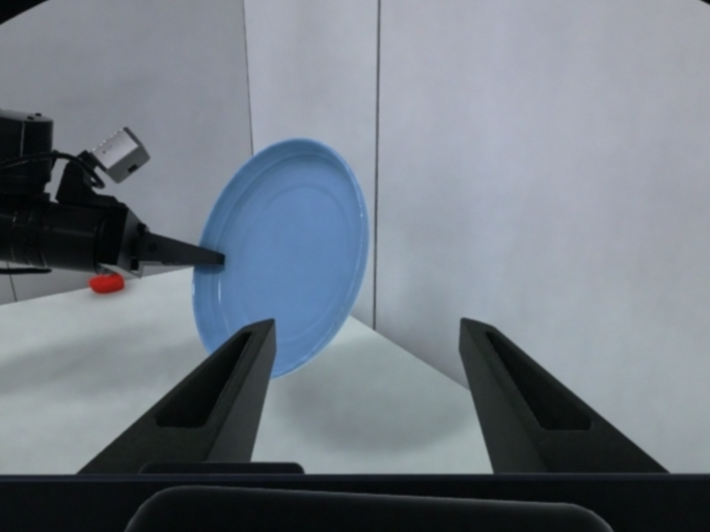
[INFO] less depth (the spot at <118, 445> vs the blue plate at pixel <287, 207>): The spot at <118, 445>.
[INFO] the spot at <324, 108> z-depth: 685 mm.
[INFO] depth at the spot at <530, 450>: 78 mm.
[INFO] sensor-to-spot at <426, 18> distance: 496 mm.
